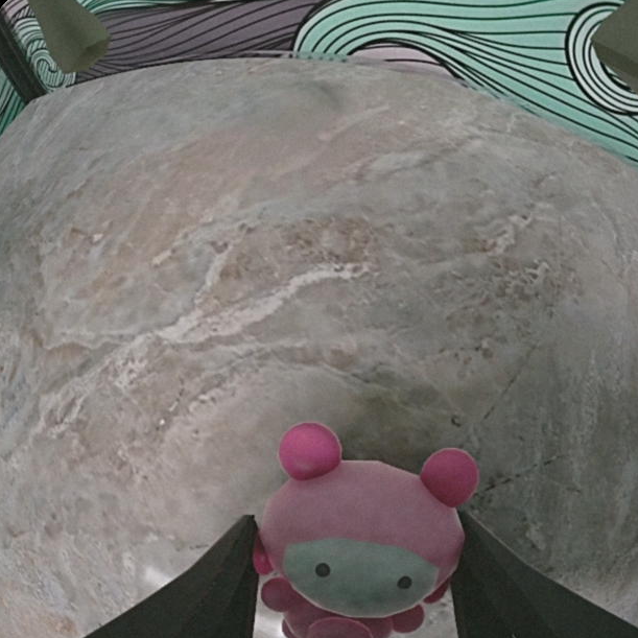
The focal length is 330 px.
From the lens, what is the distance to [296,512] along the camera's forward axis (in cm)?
6.7

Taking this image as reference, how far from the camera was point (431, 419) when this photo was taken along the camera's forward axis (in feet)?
0.366

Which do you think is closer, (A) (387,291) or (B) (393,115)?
(A) (387,291)

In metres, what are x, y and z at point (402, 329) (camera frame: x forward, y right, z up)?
(0.124, 0.032, -0.004)

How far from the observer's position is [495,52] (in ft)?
0.565

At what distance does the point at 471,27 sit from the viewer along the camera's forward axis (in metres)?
0.162

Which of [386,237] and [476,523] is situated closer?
[476,523]

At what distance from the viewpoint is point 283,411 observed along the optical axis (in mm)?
116

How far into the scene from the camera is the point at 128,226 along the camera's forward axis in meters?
0.153

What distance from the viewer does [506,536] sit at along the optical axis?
0.092 m

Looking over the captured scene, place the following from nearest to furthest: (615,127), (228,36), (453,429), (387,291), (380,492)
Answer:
1. (380,492)
2. (453,429)
3. (387,291)
4. (615,127)
5. (228,36)

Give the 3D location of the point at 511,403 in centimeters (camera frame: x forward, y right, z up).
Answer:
(11.1, 7.6, -3.3)

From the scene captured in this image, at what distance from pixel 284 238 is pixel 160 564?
0.151m

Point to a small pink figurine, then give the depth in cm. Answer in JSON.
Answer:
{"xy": [395, 538], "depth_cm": 5.8}

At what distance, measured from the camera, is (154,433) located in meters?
0.115

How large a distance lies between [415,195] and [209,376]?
0.124 metres

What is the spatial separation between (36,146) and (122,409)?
1.008 ft

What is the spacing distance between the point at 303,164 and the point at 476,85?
0.191m
